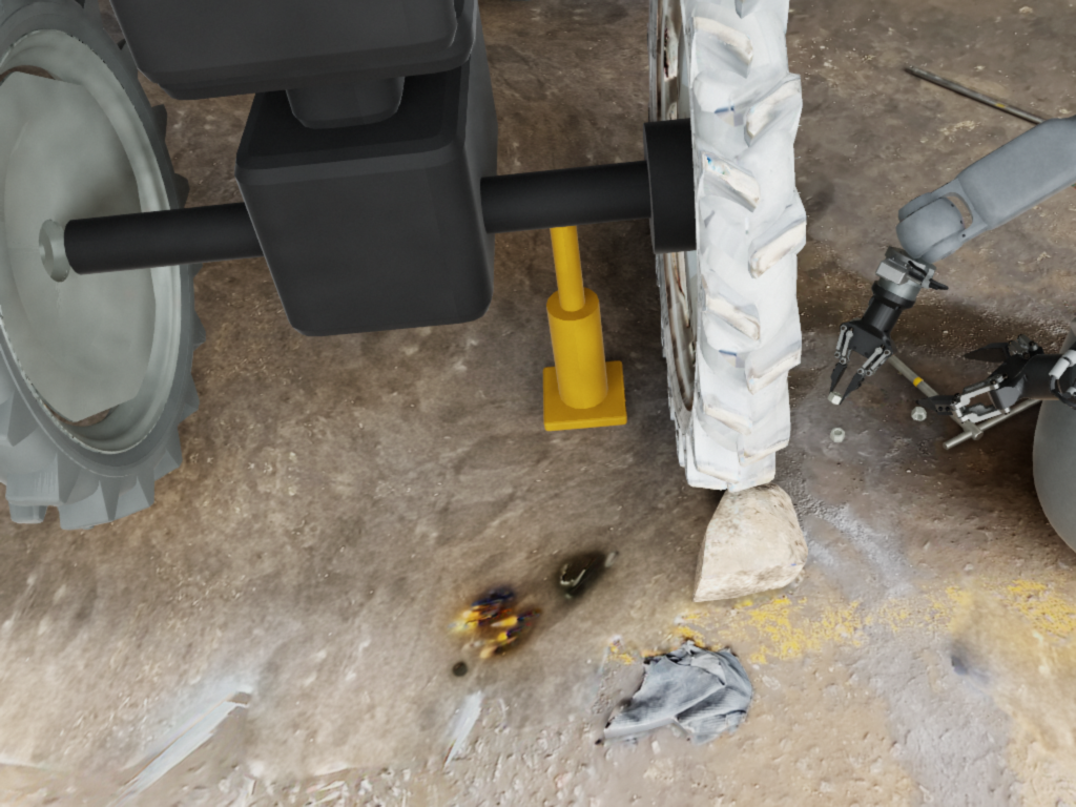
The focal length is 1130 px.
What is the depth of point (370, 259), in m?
1.553
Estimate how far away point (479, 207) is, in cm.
158.3
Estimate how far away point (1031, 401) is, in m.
1.804
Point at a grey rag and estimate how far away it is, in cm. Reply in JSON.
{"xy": [722, 686], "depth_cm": 151.2}
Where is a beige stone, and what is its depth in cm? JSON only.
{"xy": [738, 533], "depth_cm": 160.3}
